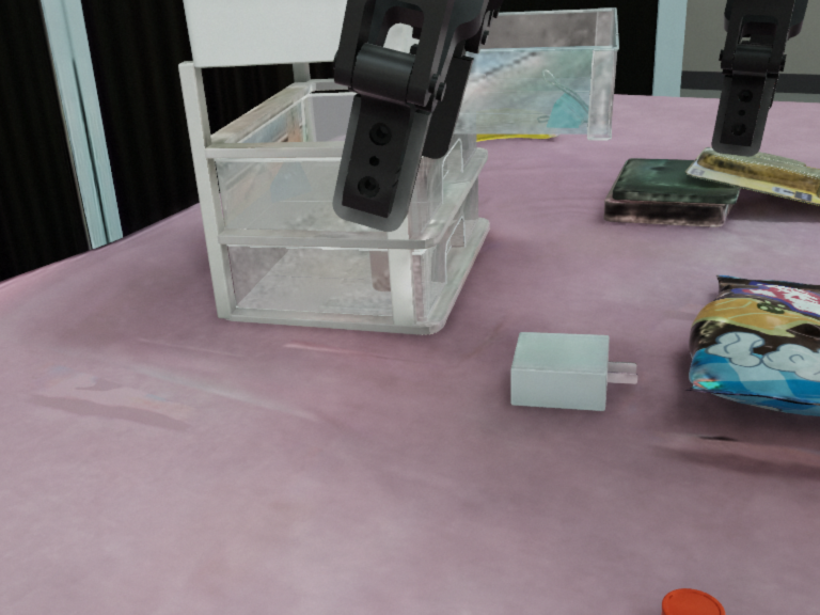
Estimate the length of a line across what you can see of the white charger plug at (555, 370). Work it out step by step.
Physical size ≈ 7.0 cm
Endpoints: (511, 369), (637, 374)
Size in the image = √((637 - 511)² + (374 - 369)²) = 126 px
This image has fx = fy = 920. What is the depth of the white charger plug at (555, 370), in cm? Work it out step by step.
Distance from the camera = focal length × physical size / size in the image = 920 × 7.0 / 126 = 51.1 cm
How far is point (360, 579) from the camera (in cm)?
41.1
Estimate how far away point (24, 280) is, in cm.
78.8
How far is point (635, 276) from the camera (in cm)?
67.3
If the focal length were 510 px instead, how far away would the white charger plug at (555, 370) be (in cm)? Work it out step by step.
Distance from the camera = focal length × physical size / size in the image = 510 × 7.0 / 126 = 28.3 cm
